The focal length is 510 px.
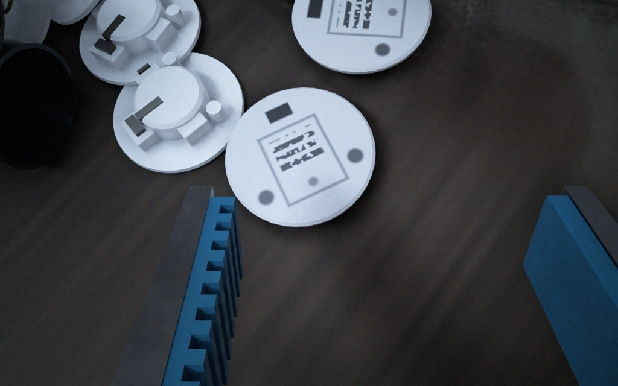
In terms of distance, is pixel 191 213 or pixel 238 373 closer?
pixel 191 213

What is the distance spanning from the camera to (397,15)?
0.142 metres

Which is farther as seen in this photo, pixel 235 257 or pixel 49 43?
pixel 49 43

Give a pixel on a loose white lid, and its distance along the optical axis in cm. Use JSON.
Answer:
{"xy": [148, 129], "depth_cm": 14.2}

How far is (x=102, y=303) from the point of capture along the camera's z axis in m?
0.135

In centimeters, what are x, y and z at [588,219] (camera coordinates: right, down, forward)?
(4.0, 0.4, 7.4)

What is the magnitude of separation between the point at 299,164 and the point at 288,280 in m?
0.030

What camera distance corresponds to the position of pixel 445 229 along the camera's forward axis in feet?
0.430

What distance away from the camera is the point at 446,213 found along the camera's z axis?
132 mm

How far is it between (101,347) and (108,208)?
0.122 ft

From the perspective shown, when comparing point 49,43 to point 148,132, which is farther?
point 49,43

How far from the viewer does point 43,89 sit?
0.153 m

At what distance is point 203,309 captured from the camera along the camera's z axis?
62 mm

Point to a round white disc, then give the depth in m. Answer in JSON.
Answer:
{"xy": [296, 155], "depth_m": 0.132}

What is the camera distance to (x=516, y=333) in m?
0.121

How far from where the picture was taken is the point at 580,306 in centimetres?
7.0

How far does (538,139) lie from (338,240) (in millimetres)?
60

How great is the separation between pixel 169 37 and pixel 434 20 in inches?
3.10

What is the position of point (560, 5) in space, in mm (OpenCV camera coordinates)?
(73, -55, 150)
